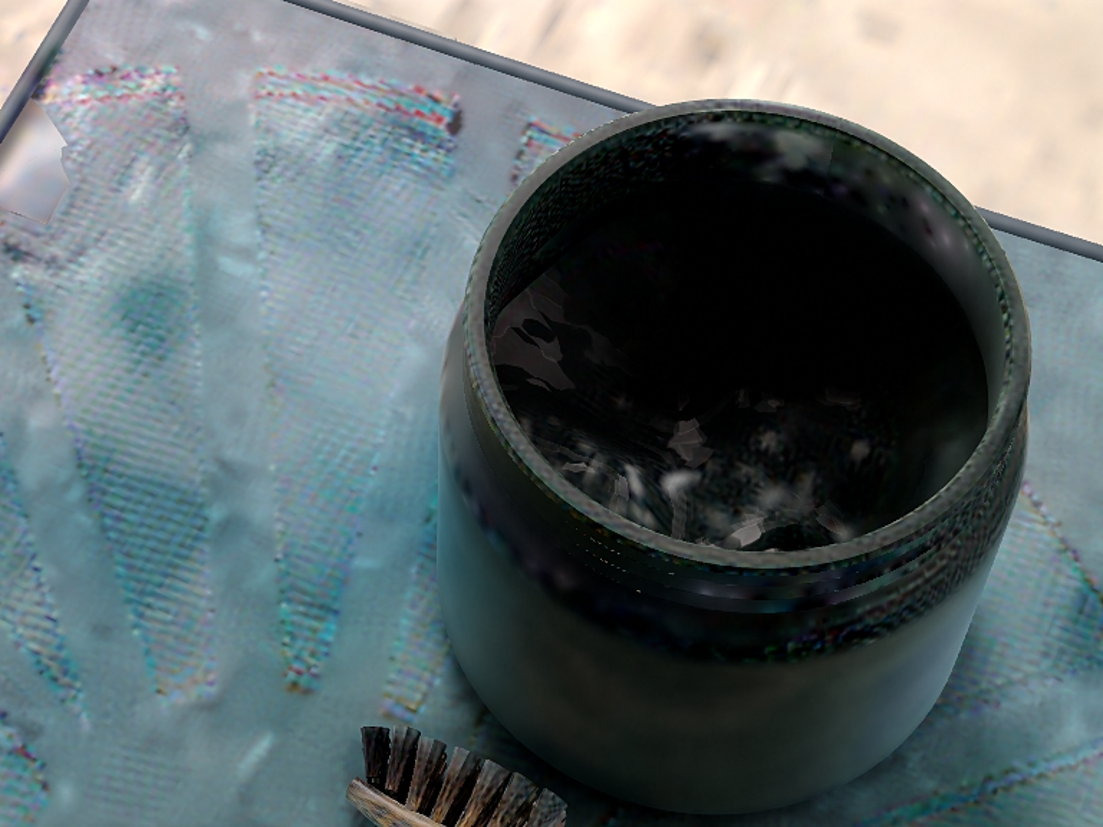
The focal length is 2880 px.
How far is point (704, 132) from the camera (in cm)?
43.8
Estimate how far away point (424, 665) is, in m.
0.471
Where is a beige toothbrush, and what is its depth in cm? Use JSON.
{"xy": [455, 787], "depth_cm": 44.6}
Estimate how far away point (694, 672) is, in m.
0.414
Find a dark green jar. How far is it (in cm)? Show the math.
Position in the image: (674, 388)
Edge pixels: (721, 814), (743, 99)
Apparent size = √((743 − 721)² + (814 − 99)²) = 715 px
Real size ≈ 11.1 cm
Distance from the camera = focal length × real size / apparent size = 2880 × 11.1 / 715 = 44.7 cm
